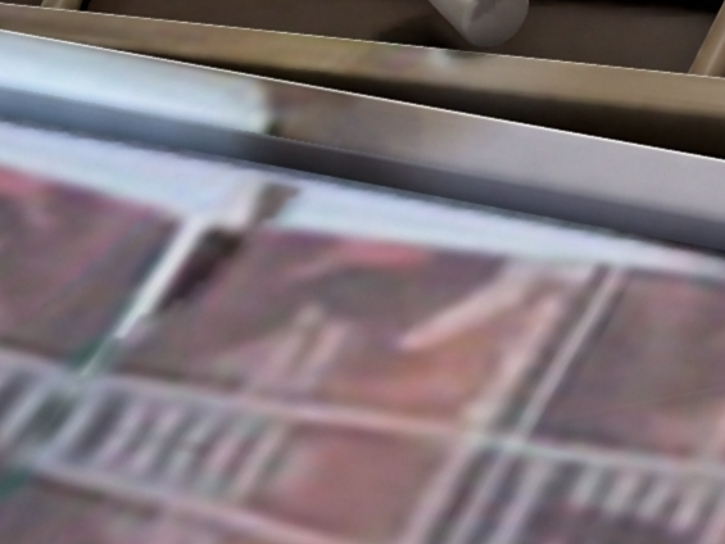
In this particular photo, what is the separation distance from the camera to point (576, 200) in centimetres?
66.9

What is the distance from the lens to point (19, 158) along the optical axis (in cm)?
69.7

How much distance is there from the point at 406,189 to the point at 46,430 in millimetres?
84

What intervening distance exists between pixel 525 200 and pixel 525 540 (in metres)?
0.085

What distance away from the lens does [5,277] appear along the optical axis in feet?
2.196

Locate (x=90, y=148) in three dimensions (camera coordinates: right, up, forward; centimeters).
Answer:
(-4.8, 2.2, 69.8)

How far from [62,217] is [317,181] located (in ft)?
0.146

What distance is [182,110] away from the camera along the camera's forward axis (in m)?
0.694

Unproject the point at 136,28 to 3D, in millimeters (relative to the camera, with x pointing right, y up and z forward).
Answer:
(-42, 45, 730)

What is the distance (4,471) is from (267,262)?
6.6cm

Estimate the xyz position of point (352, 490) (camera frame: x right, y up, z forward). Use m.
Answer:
(-0.002, -0.034, 0.620)

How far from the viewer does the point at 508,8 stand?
71.7cm

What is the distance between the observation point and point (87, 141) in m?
0.700

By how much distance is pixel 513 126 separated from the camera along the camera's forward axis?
0.684 metres

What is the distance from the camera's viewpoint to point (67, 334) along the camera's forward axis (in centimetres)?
65.6

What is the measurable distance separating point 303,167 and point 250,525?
0.094 metres

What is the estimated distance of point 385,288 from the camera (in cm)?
66.1
